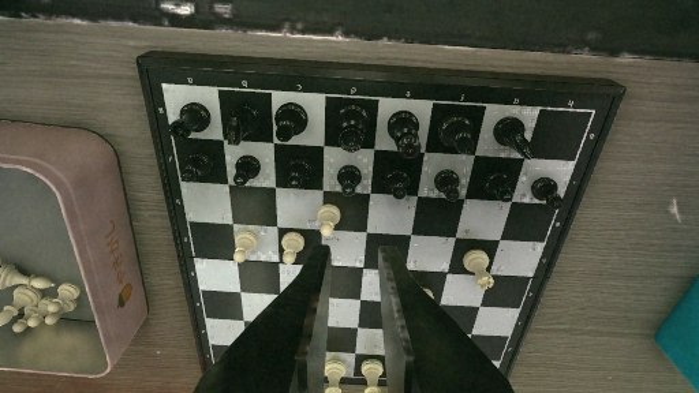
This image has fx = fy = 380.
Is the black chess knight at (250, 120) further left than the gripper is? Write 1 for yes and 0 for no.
1

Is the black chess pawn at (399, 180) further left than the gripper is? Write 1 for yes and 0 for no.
0

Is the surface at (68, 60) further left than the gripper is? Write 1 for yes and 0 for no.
1

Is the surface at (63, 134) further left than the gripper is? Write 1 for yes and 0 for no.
1

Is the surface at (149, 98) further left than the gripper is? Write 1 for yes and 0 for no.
1

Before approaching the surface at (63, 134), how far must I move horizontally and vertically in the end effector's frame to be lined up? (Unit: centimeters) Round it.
Go 19 centimeters left and 4 centimeters up.

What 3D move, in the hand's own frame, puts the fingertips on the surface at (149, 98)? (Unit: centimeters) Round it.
Go 12 centimeters left, 6 centimeters up and 9 centimeters forward.

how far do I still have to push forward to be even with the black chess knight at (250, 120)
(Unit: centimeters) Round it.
The black chess knight at (250, 120): 9 centimeters.

